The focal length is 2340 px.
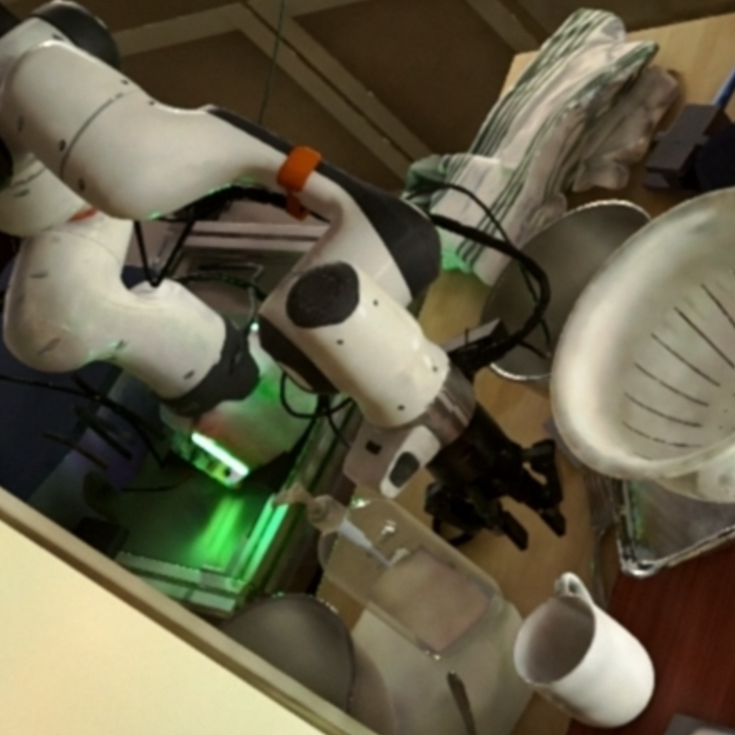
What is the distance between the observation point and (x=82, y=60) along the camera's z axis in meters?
2.089

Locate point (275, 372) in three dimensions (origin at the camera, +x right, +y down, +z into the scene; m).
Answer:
(-0.103, 0.006, 2.639)

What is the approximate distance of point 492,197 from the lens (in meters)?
2.541

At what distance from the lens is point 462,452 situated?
2012 millimetres

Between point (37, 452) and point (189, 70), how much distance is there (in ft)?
4.182

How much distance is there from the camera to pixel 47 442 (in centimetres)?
277.7

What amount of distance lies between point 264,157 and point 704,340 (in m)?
0.417

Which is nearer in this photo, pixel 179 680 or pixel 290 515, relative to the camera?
pixel 179 680

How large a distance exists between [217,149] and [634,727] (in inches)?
24.39

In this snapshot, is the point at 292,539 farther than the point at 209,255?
No

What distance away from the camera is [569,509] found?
229.0 centimetres

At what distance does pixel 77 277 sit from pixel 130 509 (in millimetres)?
453

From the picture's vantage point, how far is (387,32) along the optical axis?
141.64 inches

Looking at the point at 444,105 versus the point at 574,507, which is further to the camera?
the point at 444,105

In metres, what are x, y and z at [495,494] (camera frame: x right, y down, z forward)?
(0.114, 0.113, 2.080)

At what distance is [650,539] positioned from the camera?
1.928m

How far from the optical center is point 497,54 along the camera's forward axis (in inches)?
139.70
